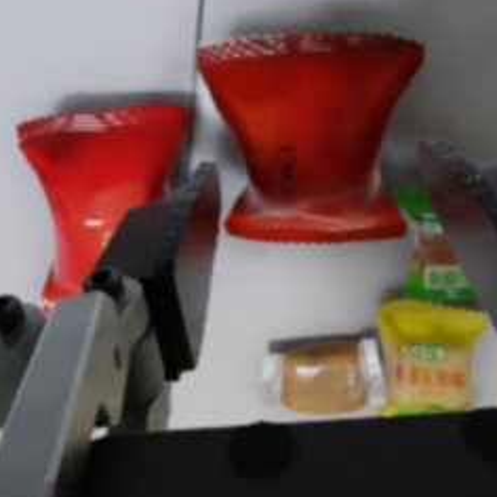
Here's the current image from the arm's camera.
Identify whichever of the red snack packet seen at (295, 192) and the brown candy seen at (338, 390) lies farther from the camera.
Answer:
The more distant is the brown candy.
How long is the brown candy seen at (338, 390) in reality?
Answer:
37 mm end to end.
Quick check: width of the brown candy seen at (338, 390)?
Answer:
That'd be about 21 mm.
